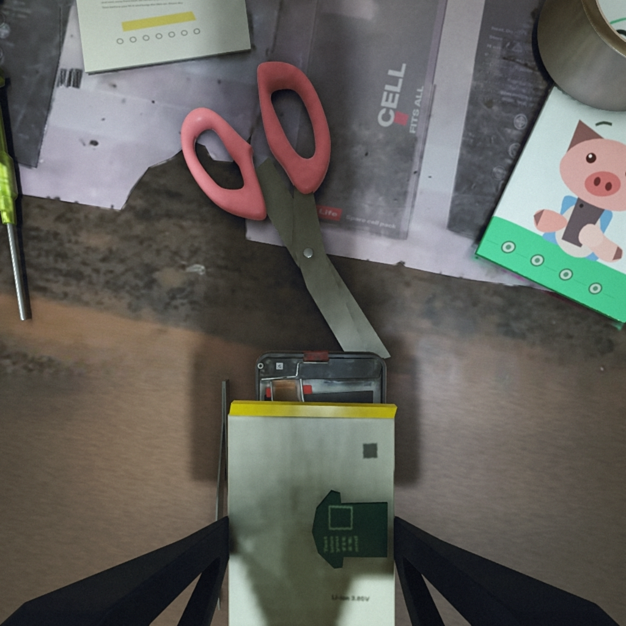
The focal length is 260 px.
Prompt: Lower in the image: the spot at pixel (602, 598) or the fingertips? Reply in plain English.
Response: The spot at pixel (602, 598) is lower in the image.

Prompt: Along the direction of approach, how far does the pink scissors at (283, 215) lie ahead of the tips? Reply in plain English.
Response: The pink scissors are 2.9 centimeters ahead.

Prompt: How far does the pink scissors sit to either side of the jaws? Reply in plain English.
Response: About 1.7 centimeters to the left, I think.

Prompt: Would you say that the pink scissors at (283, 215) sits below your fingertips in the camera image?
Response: No.

